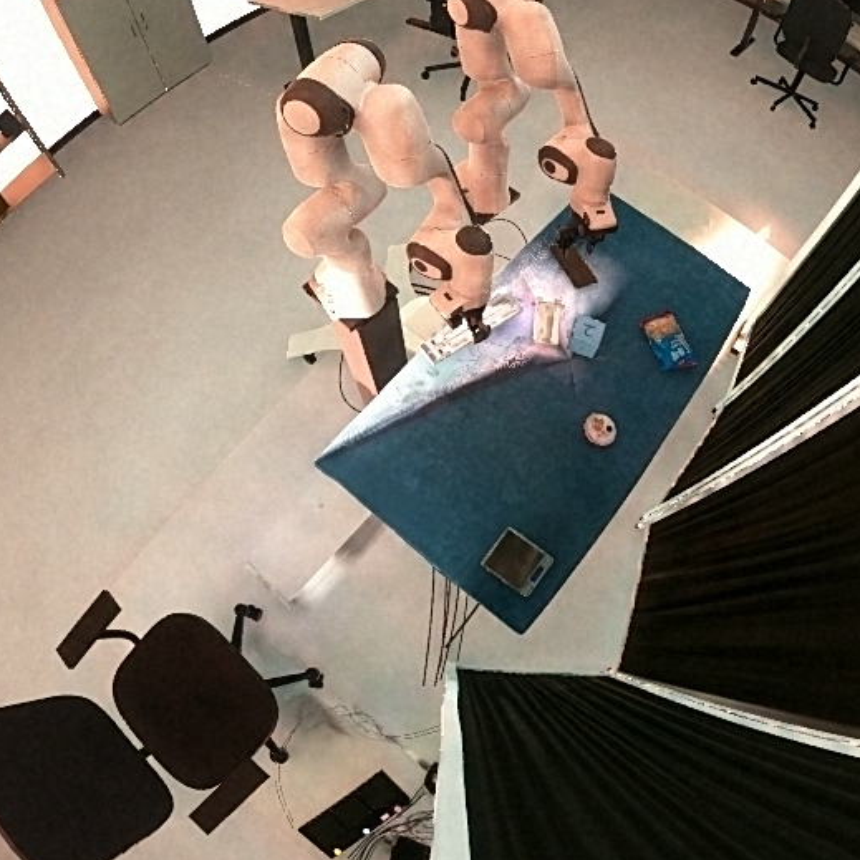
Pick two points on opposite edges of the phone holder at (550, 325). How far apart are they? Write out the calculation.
Actual size ≈ 10.5 cm
Edges: (545, 343), (550, 301)
Size in the image = √((550 − 545)² + (343 − 301)²) = 42 px
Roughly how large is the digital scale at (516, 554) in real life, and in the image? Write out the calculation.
Actual size ≈ 12.4 cm
Edges: (494, 544), (539, 578)
Size in the image = √((539 − 494)² + (578 − 544)²) = 56 px
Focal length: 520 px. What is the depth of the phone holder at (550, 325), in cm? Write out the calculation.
Depth = focal length × actual size ÷ size in the image = 520 × 10.5 ÷ 42 = 130.0 cm
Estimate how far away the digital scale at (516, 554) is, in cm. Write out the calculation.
Depth = focal length × actual size ÷ size in the image = 520 × 12.4 ÷ 56 = 115.1 cm
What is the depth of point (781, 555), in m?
0.844
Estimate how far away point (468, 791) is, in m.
0.442
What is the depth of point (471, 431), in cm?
119.6
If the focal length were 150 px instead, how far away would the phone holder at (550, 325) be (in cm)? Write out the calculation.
Depth = focal length × actual size ÷ size in the image = 150 × 10.5 ÷ 42 = 37.5 cm
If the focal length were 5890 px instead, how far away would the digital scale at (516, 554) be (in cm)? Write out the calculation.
Depth = focal length × actual size ÷ size in the image = 5890 × 12.4 ÷ 56 = 1304.2 cm
